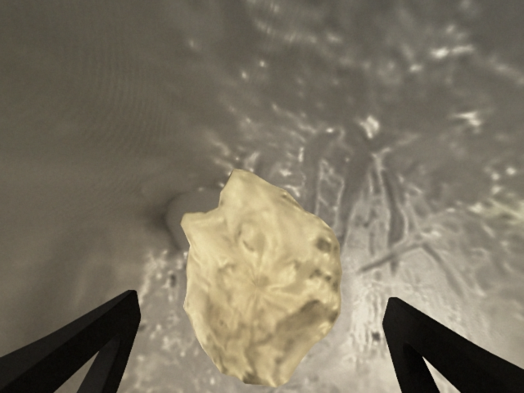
Prompt: From the camera, how far is the spot at pixel column 100, row 249?
Response: About 133 mm.

Prompt: Am I closer to the spot at pixel column 83, row 267 or to the spot at pixel column 257, row 205?
Response: The spot at pixel column 257, row 205.

Prompt: Does the end effector have to travel left to line up with the spot at pixel column 100, row 249?
Response: Yes.

